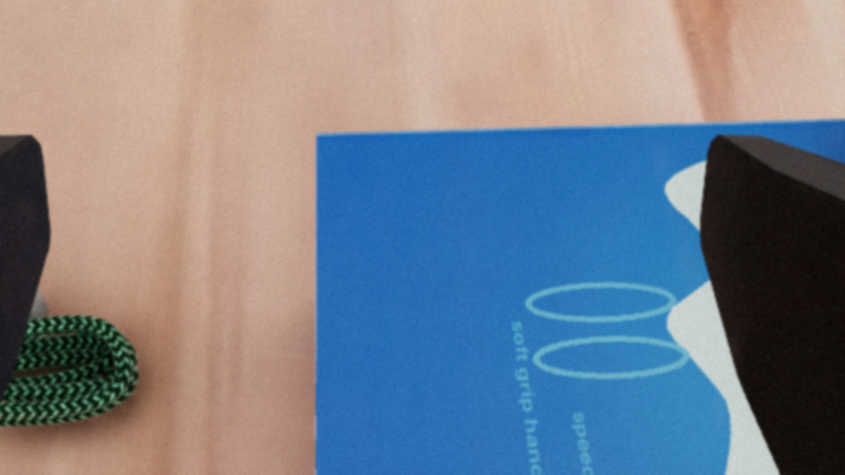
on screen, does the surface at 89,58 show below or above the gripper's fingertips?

above

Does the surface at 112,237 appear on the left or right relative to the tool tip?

left

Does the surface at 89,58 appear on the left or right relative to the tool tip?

left

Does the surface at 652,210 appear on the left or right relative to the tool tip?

right

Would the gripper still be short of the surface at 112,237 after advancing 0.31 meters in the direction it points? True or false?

false

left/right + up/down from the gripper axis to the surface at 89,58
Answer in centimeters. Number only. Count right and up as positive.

(-9.2, -6.4)

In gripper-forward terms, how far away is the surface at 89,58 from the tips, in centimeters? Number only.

24.6

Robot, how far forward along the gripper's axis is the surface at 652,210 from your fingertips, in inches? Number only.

4.7

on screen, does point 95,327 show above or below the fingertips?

below

